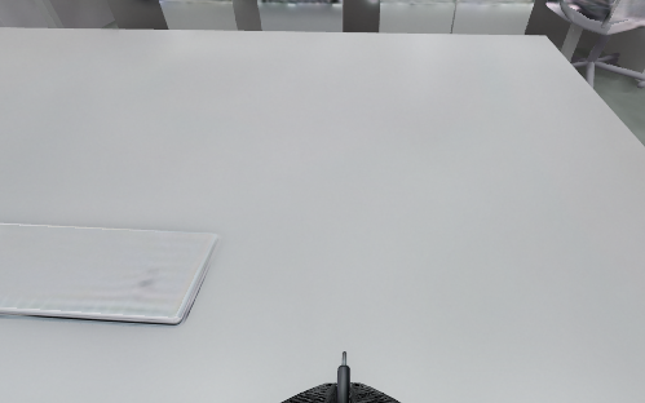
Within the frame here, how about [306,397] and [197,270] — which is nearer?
[306,397]

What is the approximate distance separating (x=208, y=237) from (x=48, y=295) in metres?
0.12

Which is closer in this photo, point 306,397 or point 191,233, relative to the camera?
point 306,397

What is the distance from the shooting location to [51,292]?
11.95 inches

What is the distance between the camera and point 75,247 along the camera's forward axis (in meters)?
0.33

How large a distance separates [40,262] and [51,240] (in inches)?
0.94

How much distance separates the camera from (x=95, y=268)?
31.6 centimetres

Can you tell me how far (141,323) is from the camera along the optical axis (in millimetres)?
283

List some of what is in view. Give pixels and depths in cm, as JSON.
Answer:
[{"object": "long white flat strip", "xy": [138, 296], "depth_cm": 29.3}]

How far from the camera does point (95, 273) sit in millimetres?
313

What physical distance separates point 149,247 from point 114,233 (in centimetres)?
4.1

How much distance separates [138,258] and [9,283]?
0.10 m

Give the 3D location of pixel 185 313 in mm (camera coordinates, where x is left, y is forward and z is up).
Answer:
(100, 285, -83)

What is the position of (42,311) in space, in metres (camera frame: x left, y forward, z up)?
(0.204, 0.293, -0.081)

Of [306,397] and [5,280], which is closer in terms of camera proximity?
[306,397]

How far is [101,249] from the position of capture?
33.0 cm

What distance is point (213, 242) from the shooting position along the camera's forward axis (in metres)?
0.33

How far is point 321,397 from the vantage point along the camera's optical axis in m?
0.17
